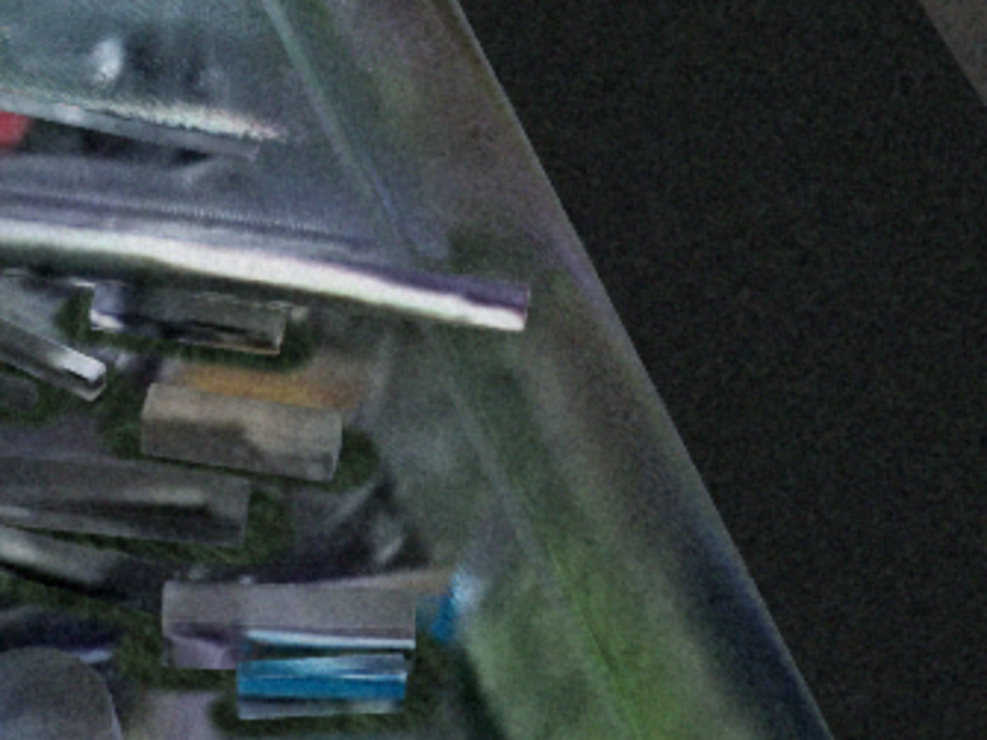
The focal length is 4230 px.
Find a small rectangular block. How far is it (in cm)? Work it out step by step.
Pixel: (331, 682)
Endpoints: (236, 690), (406, 682)
Span in the image = √((406 − 236)² + (690 − 682)²) = 170 px
Actual span ≈ 4.8 cm
Distance from the camera = focal length × actual span / span in the image = 4230 × 4.8 / 170 = 119.4 cm
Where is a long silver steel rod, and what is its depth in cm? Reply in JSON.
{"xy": [60, 246], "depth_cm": 131.0}
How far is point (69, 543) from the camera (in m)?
1.24
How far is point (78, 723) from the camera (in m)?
1.14
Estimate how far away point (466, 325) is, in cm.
130.0
